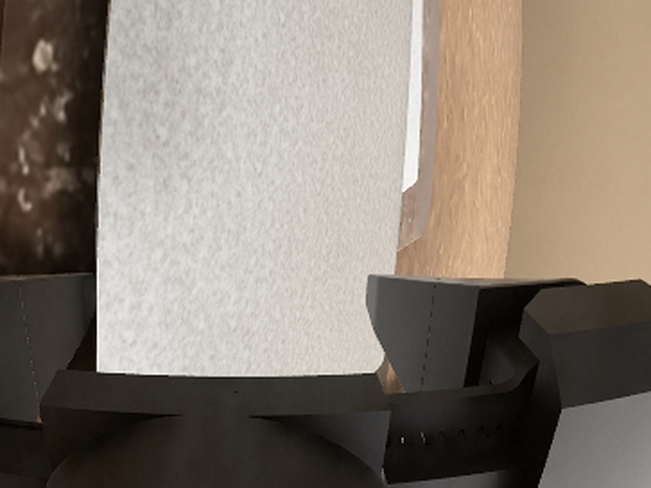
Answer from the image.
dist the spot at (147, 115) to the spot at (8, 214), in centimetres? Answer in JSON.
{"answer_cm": 5.1}
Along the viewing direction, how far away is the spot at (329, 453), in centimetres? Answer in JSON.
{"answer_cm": 7.7}
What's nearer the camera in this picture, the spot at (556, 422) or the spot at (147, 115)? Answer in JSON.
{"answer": "spot at (556, 422)"}
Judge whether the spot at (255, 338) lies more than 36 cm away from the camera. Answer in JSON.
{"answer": false}
